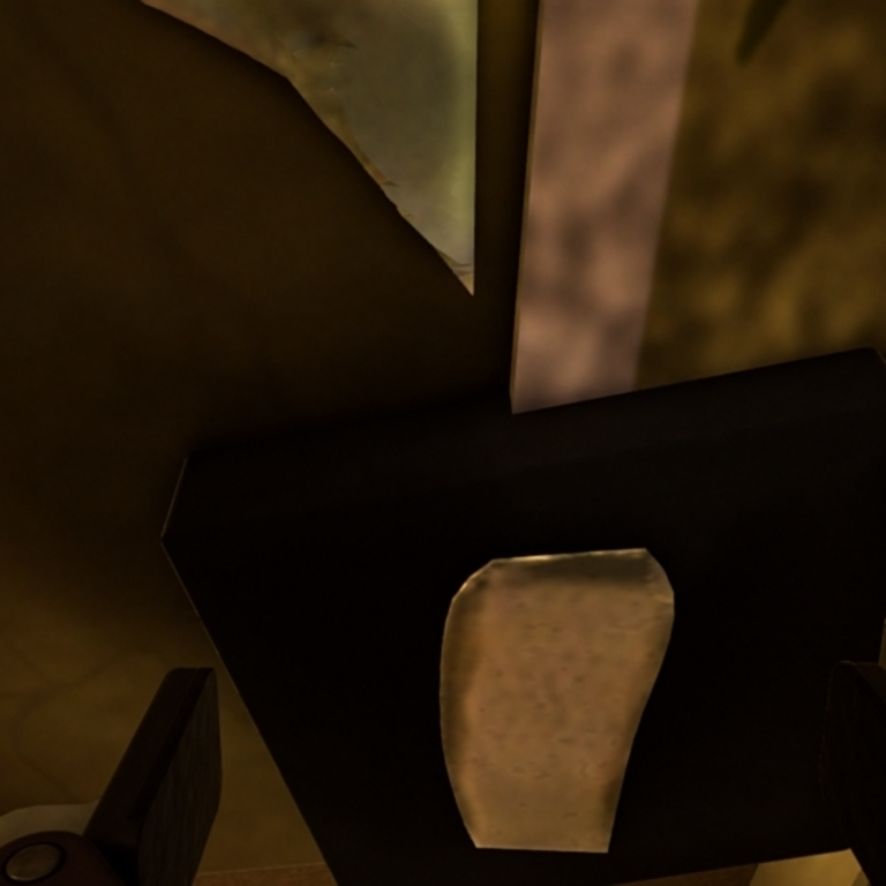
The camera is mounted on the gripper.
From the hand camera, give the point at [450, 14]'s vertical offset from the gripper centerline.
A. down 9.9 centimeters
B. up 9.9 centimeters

B

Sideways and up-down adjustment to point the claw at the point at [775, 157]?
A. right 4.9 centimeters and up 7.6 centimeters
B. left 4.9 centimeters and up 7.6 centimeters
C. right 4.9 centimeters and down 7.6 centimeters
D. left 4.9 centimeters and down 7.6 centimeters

A

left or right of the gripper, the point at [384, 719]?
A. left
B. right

A

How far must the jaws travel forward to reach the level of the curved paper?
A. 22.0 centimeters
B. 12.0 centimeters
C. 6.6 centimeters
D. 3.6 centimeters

C

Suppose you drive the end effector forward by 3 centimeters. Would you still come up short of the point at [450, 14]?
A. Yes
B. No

A

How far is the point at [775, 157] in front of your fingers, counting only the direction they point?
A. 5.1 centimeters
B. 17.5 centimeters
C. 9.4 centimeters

A

